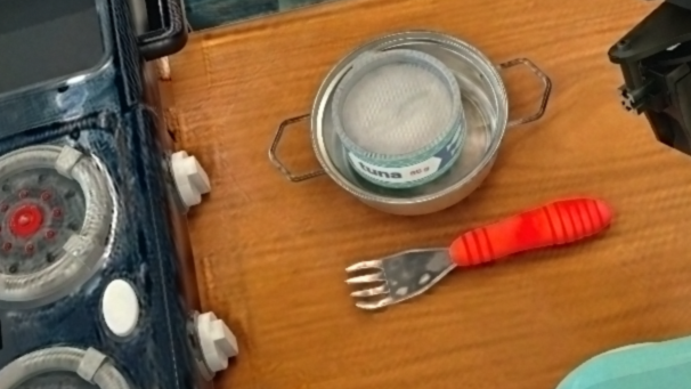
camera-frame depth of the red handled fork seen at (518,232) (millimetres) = 676
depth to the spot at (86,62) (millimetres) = 779
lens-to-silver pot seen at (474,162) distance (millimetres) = 715
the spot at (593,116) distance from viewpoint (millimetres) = 714
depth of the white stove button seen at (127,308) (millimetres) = 665
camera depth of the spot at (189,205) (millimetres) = 723
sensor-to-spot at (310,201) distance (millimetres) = 724
